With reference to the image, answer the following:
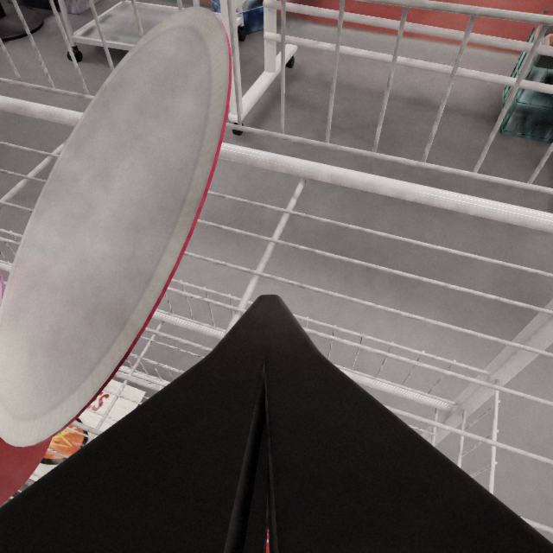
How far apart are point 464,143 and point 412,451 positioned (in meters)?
1.40

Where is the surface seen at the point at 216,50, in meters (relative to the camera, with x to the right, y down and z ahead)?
(-0.010, -0.036, 0.066)

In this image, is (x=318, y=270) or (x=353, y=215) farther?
(x=353, y=215)

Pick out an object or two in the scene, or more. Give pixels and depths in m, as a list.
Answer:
- container [163,125]: 0.071 m
- white wire rack [530,339]: 0.293 m

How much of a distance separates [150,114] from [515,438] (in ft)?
2.80

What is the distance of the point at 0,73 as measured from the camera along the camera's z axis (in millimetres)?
1485

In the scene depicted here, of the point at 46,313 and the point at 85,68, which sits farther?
the point at 85,68

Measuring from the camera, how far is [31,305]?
0.300 ft

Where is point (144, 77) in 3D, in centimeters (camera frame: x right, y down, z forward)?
(-2.8, -4.3, 8.8)

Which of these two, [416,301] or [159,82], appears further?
[416,301]

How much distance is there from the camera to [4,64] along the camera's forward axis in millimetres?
1526

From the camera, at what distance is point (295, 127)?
4.241 feet

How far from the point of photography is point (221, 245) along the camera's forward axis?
1.00 metres

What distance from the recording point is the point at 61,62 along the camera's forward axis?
5.036 feet

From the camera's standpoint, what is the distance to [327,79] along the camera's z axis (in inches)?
57.85

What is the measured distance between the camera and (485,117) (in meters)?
1.33

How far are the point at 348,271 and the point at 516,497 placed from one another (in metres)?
0.52

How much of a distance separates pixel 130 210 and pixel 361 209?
104.8 centimetres
